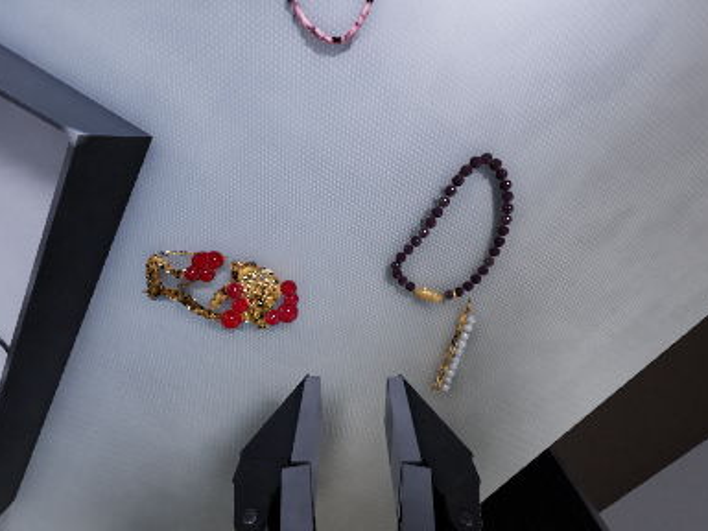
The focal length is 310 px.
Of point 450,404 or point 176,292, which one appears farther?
point 450,404

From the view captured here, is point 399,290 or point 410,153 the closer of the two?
point 410,153

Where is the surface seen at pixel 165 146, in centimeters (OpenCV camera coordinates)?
(-8.8, -5.6, 14.4)

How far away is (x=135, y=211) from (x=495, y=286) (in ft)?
0.63

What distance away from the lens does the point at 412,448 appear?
3.85 inches

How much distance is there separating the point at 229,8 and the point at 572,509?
56.4cm

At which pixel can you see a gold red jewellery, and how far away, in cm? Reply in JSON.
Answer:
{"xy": [262, 312], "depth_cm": 17.1}

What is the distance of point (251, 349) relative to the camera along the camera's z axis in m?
0.19

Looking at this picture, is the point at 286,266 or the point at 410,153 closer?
the point at 410,153

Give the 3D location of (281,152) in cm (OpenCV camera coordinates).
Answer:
(-3.4, -5.3, 14.6)

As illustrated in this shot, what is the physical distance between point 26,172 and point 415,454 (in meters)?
0.21

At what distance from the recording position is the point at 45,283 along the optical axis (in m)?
0.13

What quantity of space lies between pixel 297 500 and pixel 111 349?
16.7 centimetres

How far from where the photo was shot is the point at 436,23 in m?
0.13

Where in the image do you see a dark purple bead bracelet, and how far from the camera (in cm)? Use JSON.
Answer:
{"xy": [443, 200], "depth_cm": 14.4}

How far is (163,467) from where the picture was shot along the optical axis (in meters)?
0.22

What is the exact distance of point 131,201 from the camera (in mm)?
153

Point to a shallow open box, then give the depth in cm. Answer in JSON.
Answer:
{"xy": [17, 179], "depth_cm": 14.5}

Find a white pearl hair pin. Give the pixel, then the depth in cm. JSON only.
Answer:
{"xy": [465, 321], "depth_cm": 17.7}

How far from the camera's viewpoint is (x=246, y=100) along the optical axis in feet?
0.45

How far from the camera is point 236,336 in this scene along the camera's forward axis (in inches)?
7.22
